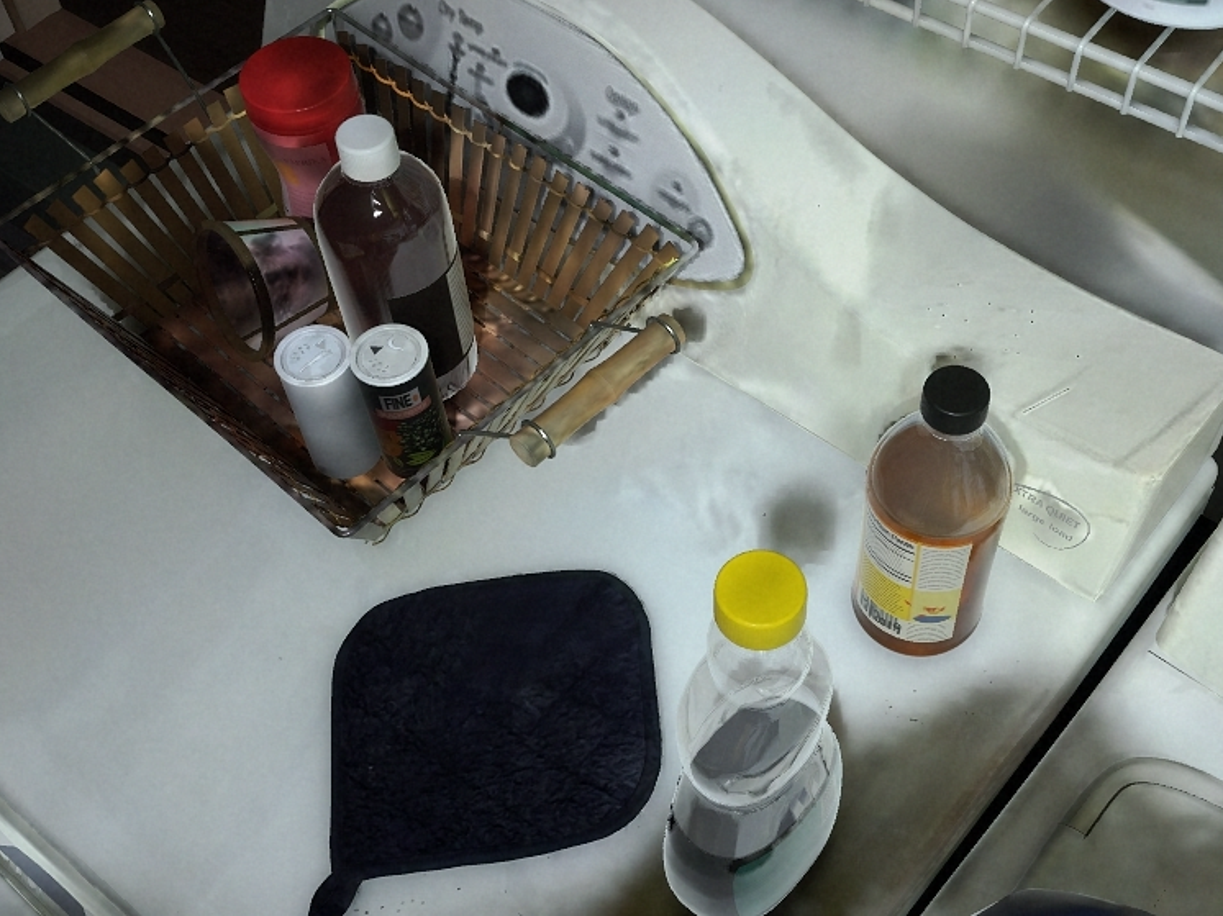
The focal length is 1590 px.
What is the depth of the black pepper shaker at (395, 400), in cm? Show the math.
Physical span ≈ 4.0 cm
Opposite edges: (367, 411), (437, 386)
Apparent span = √((437 - 367)² + (411 - 386)²) = 74 px
Distance = focal length · physical span / apparent span = 1590 · 4.0 / 74 = 85.9 cm
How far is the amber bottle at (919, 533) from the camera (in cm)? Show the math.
Physical span ≈ 6.6 cm
Opposite edges: (860, 522), (996, 549)
Apparent span = √((996 - 860)² + (549 - 522)²) = 139 px
Distance = focal length · physical span / apparent span = 1590 · 6.6 / 139 = 75.5 cm
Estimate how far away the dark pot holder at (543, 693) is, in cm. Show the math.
Physical span ≈ 16.7 cm
Opposite edges: (331, 759), (658, 712)
Apparent span = √((658 - 331)² + (759 - 712)²) = 330 px
Distance = focal length · physical span / apparent span = 1590 · 16.7 / 330 = 80.5 cm
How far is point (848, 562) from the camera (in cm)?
87.0
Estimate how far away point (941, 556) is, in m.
0.75
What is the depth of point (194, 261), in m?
0.95
